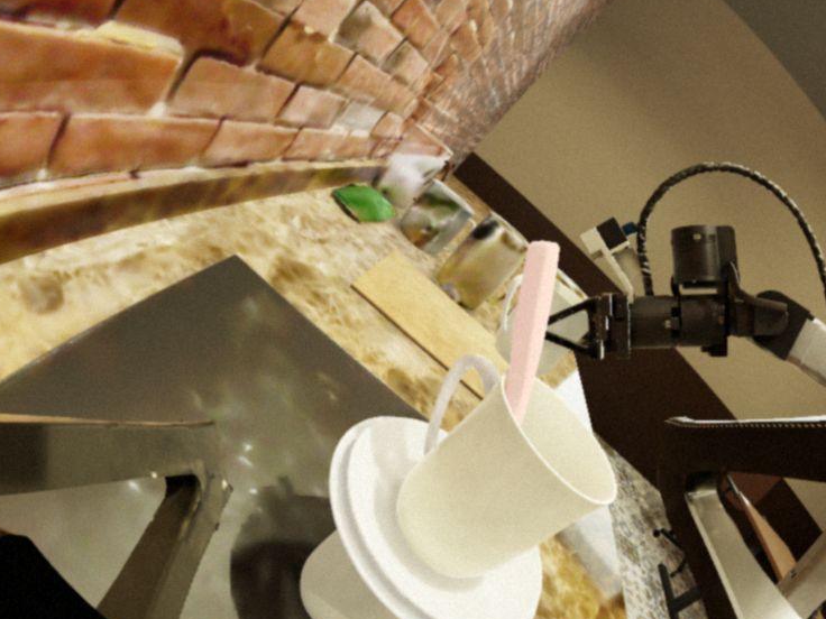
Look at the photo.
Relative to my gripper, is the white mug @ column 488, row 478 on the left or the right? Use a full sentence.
With respect to the fingers, the white mug @ column 488, row 478 is located on the right.

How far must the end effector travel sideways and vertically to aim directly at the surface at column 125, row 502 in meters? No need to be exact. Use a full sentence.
To line the gripper up with the surface at column 125, row 502, it should move 0.20 m to the left and 0.11 m down.

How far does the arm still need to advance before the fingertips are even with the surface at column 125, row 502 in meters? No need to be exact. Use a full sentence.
In the pointing direction, the distance still to close between the jaws and the surface at column 125, row 502 is 0.14 m.

